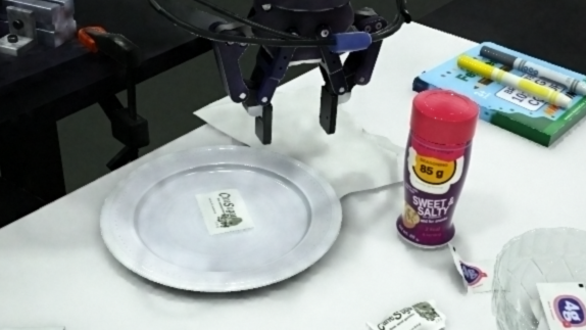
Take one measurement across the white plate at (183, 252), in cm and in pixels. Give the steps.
True size ≈ 18.7 cm
Edges: (100, 218), (341, 218)
Size in the image = 341 - 100 = 241 px
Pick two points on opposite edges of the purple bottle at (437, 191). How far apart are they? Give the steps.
True size ≈ 4.4 cm
Edges: (403, 186), (460, 195)
Size in the image = √((460 - 403)² + (195 - 186)²) = 58 px
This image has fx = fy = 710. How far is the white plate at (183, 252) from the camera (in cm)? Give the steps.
Distance = focal length · true size / size in the image = 710 · 18.7 / 241 = 55.1 cm
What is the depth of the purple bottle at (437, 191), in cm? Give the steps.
Distance = focal length · true size / size in the image = 710 · 4.4 / 58 = 53.9 cm
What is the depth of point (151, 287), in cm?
50.6
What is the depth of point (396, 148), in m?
0.693
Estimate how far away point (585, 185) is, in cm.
66.7
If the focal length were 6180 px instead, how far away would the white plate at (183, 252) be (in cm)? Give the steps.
Distance = focal length · true size / size in the image = 6180 · 18.7 / 241 = 479.5 cm
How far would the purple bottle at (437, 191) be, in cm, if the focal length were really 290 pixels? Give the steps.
Distance = focal length · true size / size in the image = 290 · 4.4 / 58 = 22.0 cm
